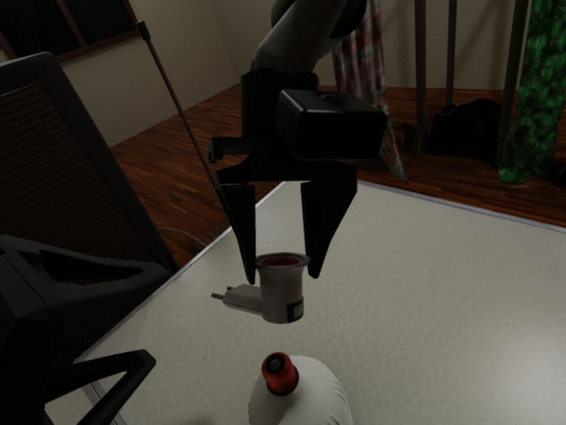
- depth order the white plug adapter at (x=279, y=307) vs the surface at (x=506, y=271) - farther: The surface at (x=506, y=271).
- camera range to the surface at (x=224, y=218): 206.7 cm.
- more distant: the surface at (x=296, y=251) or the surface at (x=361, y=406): The surface at (x=296, y=251).
